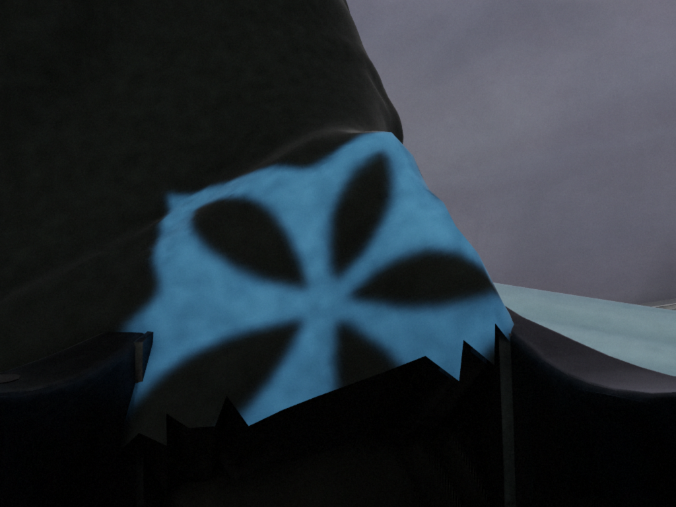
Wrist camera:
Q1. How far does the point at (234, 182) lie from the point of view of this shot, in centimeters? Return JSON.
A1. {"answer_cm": 12.4}

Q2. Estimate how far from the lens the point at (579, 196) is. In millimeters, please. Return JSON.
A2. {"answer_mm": 697}

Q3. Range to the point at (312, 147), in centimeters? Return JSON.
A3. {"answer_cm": 11.9}

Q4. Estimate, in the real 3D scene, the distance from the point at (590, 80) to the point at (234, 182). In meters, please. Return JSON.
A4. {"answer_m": 0.591}

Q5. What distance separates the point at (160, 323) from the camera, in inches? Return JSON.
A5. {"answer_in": 4.0}

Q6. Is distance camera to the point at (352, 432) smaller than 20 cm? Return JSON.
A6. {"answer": true}

